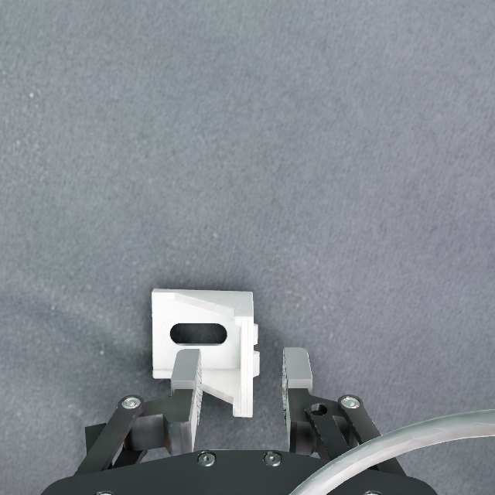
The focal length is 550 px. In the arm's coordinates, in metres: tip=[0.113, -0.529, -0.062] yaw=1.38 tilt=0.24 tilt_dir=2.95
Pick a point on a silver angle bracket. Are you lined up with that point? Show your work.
Silver angle bracket: pixel (237, 360)
Where the gripper would land: (243, 347)
Error right in the picture ≈ -0.003 m
Error up in the picture ≈ -0.006 m
Picture right, in the arm's axes = (cos(yaw), sin(yaw)) = (cos(1.38), sin(1.38)) = (0.190, 0.982)
Picture up, in the arm's axes = (-sin(yaw), cos(yaw)) = (-0.982, 0.190)
Move = error right * picture right + error up * picture up = -0.003 * (0.190, 0.982) + (-0.006) * (-0.982, 0.190) = (0.005, -0.004) m
New position = tip + move = (0.113, -0.529) + (0.005, -0.004) = (0.118, -0.533) m
Distance to move = sqrt(0.005^2 + (-0.004)^2) = 0.006 m
Lined up (within 0.02 m)? 0.006 < 0.02, so yes
